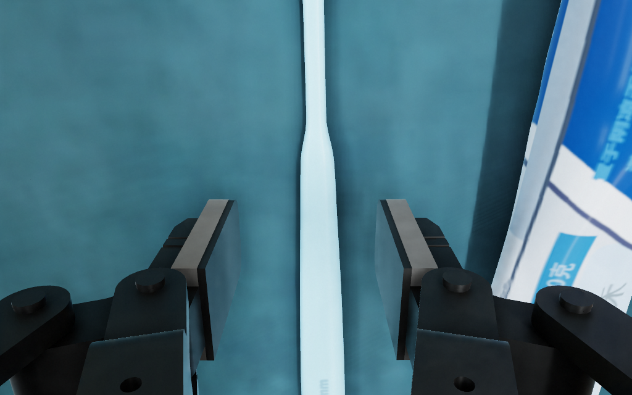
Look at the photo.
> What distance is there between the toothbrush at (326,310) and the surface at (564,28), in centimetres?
10.4
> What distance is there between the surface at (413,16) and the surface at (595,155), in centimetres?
5.8
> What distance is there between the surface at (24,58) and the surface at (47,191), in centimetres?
3.9
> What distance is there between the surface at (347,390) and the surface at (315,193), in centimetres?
8.5
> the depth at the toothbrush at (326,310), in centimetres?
16.2
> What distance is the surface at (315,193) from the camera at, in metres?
0.146
